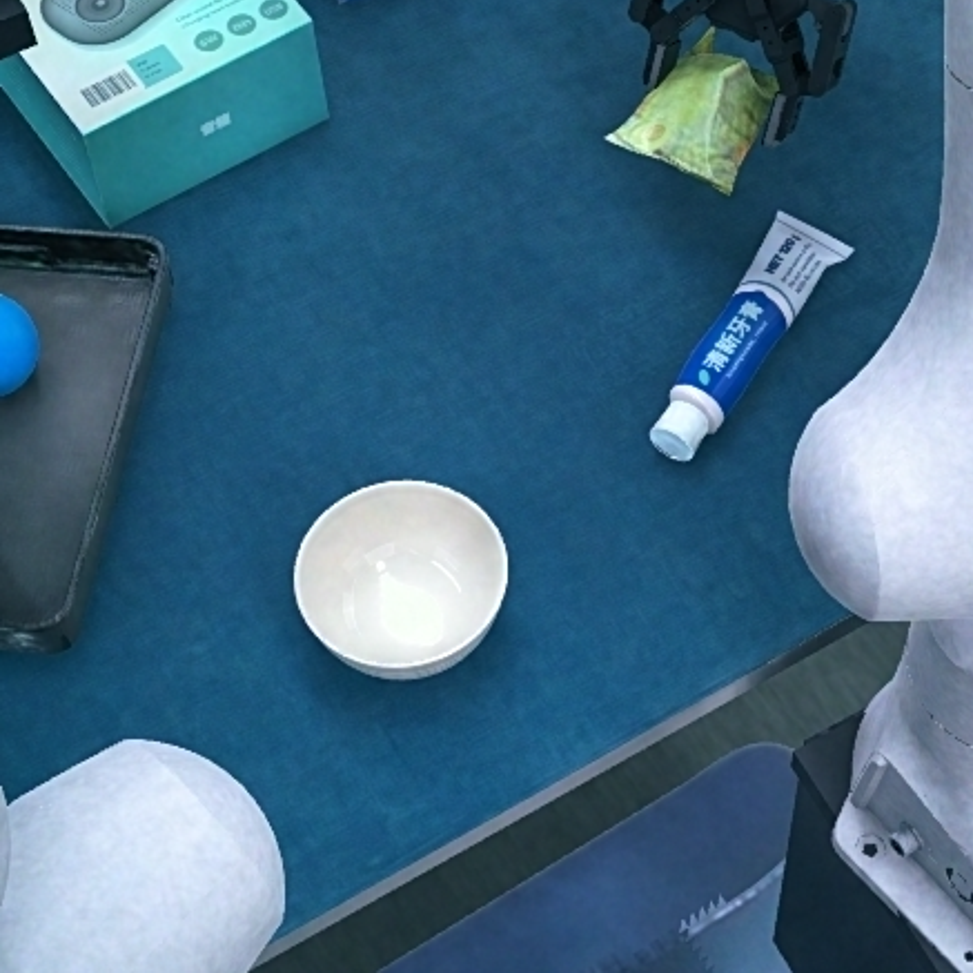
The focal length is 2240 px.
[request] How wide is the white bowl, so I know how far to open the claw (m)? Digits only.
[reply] 0.12
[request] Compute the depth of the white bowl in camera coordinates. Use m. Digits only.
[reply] 1.31
